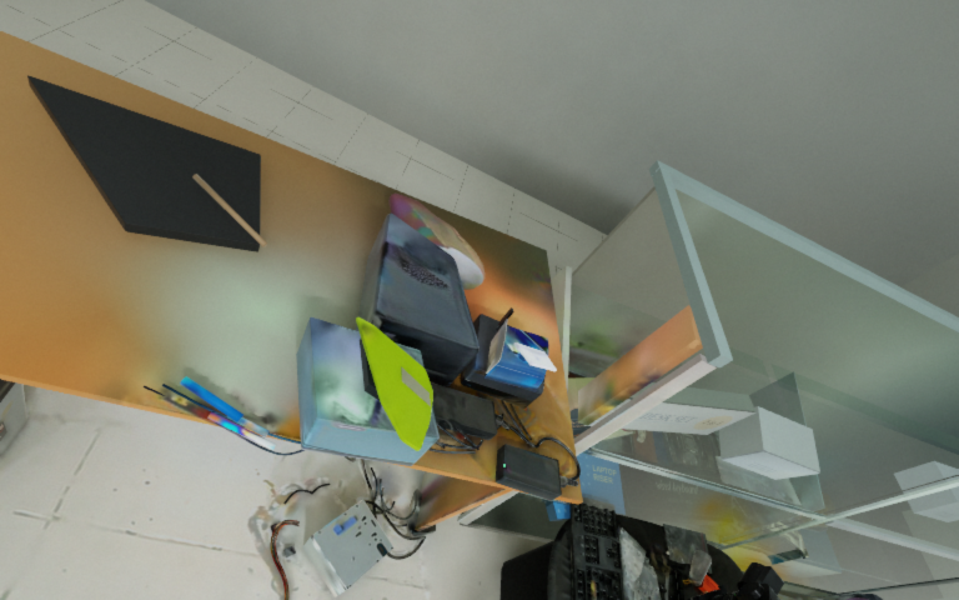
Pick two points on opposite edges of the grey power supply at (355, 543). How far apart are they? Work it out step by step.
Physical span ≈ 19.6 cm
Edge pixels: (317, 570), (380, 526)
Apparent span = sqrt((380 - 317)^2 + (570 - 526)^2) = 77 px
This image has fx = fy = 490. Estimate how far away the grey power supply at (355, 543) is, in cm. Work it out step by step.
Distance from the camera = focal length * physical span / apparent span = 490 * 19.6 / 77 = 124.7 cm
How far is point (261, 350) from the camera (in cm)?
74.5
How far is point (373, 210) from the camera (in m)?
1.040
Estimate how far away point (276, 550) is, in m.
1.227
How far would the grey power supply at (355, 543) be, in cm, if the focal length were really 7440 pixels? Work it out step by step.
Distance from the camera = focal length * physical span / apparent span = 7440 * 19.6 / 77 = 1893.8 cm
